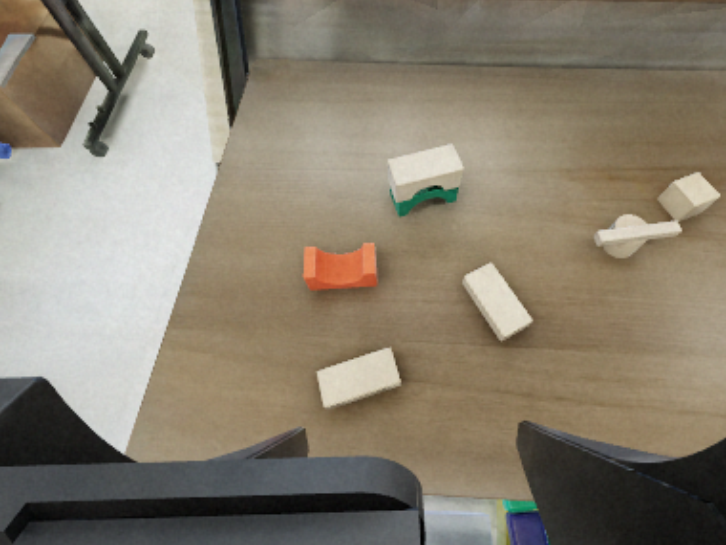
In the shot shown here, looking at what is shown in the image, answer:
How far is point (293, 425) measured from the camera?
0.33m

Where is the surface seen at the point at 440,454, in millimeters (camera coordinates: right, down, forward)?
(60, 132, 312)

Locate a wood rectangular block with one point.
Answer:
(499, 310)

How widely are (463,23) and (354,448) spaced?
1.514 feet

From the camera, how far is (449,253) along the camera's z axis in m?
0.38

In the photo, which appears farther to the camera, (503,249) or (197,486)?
(503,249)

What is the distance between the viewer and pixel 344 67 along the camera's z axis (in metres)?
0.49

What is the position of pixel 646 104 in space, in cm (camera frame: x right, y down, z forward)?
(32.6, -19.2, 43.0)

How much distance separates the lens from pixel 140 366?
1.10 metres

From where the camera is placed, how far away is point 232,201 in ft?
1.39

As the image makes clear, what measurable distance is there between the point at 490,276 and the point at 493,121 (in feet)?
0.65

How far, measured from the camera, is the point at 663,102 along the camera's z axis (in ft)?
1.41

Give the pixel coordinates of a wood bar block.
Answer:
[606, 236]

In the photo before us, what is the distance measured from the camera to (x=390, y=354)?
0.33 meters

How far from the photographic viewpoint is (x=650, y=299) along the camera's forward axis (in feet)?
1.12

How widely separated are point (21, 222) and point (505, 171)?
4.779 feet

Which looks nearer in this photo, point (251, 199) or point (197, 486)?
point (197, 486)

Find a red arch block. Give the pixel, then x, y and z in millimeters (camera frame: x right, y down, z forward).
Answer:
(356, 270), at (-3, -3, 363)

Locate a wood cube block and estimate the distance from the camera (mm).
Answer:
[692, 196], 345 mm

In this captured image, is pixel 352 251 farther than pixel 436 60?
No

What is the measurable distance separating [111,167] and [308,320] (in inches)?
51.81
